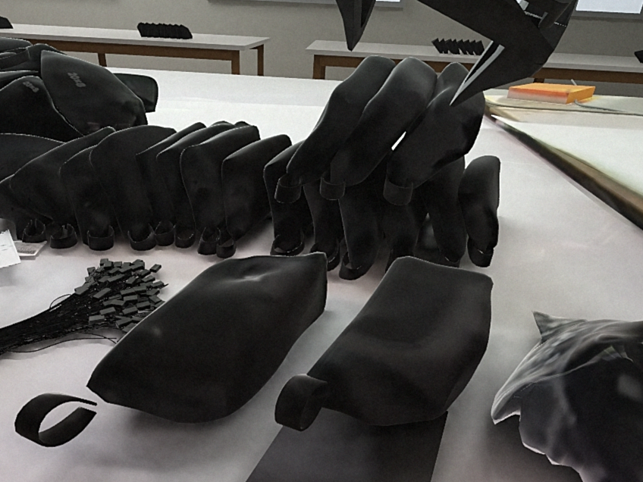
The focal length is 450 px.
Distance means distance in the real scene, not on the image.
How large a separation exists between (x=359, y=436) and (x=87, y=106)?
0.602 meters

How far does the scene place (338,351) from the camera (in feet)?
0.751

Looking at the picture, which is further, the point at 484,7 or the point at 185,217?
the point at 185,217

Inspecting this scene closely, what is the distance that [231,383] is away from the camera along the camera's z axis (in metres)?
0.240

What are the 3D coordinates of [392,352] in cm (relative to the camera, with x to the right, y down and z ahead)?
(3.7, 5.8, 23.7)

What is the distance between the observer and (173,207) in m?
0.450

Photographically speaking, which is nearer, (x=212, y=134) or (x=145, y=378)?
(x=145, y=378)

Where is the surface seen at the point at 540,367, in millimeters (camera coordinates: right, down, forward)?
(120, 70, 254)

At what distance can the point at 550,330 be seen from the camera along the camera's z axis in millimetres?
329

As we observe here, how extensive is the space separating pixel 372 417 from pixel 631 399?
117 millimetres

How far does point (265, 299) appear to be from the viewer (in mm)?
276

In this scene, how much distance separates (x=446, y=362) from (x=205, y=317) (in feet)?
0.441

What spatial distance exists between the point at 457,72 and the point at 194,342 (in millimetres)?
348

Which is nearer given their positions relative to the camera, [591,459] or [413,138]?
[591,459]

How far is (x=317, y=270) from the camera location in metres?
0.329

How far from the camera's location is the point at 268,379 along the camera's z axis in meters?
0.278

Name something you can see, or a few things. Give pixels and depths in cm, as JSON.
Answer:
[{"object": "black pouch", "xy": [347, 115], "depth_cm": 37.5}]

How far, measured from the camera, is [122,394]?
0.773ft
